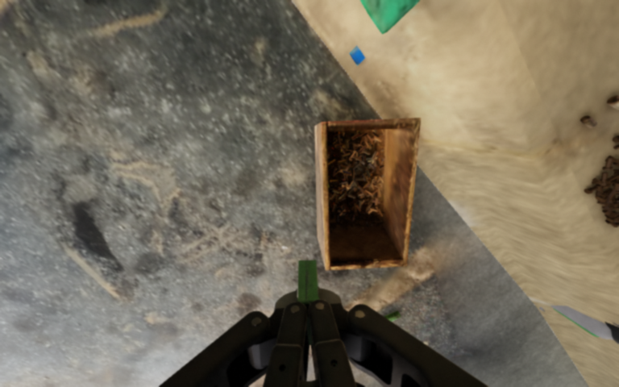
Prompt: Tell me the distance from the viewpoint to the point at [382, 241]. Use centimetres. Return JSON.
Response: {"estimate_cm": 31.2}

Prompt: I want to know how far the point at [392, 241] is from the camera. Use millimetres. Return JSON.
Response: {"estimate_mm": 311}

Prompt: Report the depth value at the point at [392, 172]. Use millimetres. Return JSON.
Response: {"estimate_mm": 291}

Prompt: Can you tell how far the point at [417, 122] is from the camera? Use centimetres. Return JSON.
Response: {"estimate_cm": 22.5}

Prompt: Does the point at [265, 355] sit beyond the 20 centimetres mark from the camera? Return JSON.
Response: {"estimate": false}

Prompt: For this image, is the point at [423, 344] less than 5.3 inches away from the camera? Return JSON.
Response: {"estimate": true}

